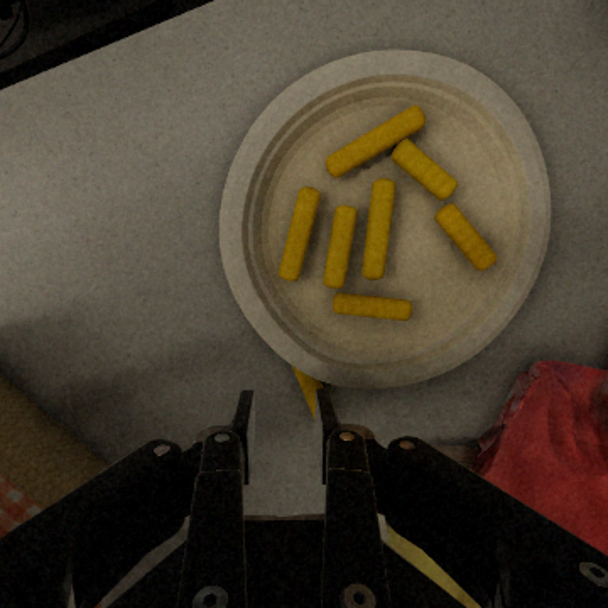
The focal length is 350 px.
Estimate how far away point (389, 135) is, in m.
0.181
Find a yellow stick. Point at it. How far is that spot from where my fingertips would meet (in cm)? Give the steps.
Where the fingertips would meet: at (286, 410), depth ~ 16.2 cm
Yellow stick: at (352, 161), depth ~ 18.4 cm
Ahead = object depth - fingertip depth = 18.4 - 16.2 = 2.2 cm
Right of the fingertips ~ 3.4 cm
Down from the fingertips ~ -12.2 cm
Total distance = sqrt(ahead**2 + right**2 + down**2) = sqrt(2.2**2 + 3.4**2 + (-12.2)**2) = 12.9 cm
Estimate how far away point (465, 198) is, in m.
0.197
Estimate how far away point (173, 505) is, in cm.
10.8
